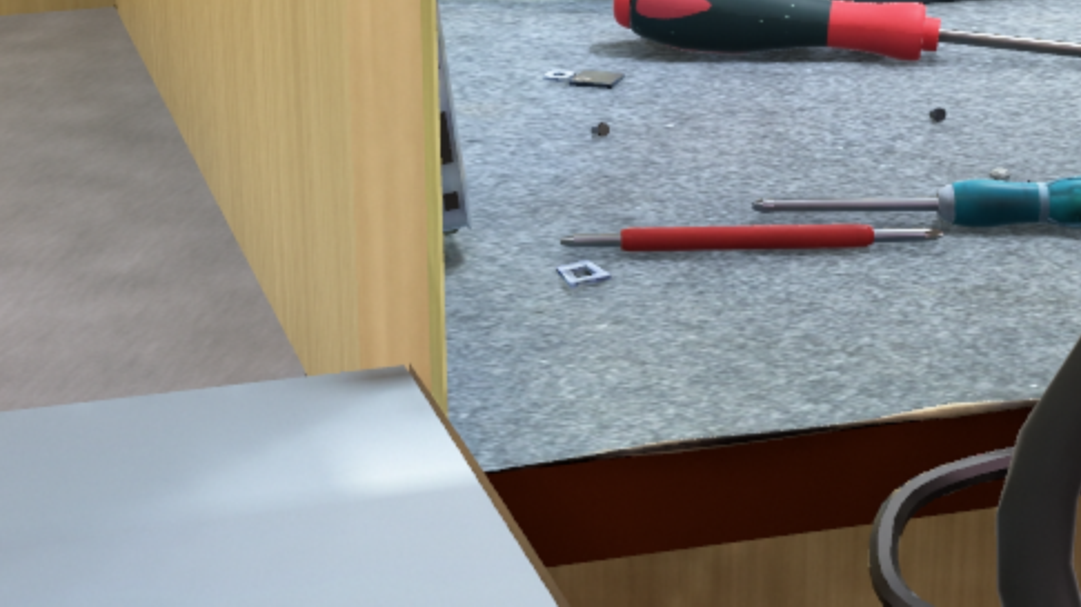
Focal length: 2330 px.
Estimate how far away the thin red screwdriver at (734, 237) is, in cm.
63.0
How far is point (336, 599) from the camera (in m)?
0.387
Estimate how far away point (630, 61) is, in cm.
82.4
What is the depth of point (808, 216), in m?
0.656
